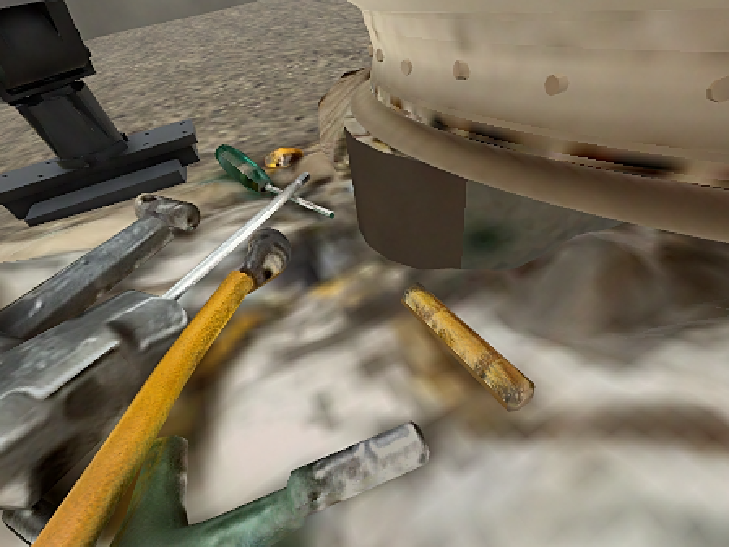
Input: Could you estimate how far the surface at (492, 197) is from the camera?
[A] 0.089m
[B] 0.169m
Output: [B]
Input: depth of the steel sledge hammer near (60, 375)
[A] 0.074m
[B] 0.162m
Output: [B]
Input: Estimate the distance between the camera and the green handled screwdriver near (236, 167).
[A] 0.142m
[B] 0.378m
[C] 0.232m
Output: [B]
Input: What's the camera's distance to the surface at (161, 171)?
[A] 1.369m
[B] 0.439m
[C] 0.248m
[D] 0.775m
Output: [B]
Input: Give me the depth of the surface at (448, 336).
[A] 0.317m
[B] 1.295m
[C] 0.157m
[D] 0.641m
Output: [C]
